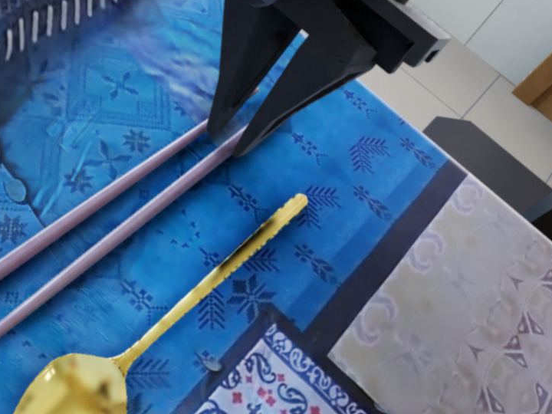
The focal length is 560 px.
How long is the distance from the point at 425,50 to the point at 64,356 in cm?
18.0

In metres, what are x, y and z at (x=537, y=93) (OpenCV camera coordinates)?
(0.803, -0.350, 1.799)

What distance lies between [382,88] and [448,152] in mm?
482

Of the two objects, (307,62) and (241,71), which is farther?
(241,71)

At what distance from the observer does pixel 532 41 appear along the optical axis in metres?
1.763

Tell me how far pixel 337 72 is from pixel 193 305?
114 mm

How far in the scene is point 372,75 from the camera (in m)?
1.666

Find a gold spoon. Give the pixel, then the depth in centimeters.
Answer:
(85,412), 21.1 centimeters

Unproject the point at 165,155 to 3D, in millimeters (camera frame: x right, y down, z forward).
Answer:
(-56, -26, 278)

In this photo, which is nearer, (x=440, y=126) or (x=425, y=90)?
(x=440, y=126)

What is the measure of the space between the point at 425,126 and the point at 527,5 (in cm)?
48.8

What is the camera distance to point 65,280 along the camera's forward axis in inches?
9.06

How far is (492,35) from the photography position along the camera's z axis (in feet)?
5.976

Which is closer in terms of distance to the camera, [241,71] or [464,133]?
[241,71]

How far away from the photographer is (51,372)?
0.682 ft

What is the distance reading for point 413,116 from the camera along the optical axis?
1.636 m

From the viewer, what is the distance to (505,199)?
47.83 inches

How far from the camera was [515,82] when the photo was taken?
1865 millimetres
